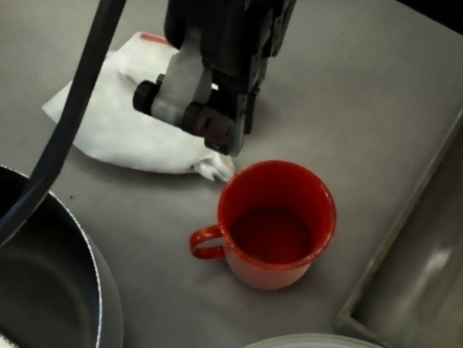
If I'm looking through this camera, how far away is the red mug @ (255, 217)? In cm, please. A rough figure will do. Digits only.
43

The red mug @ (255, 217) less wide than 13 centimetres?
yes

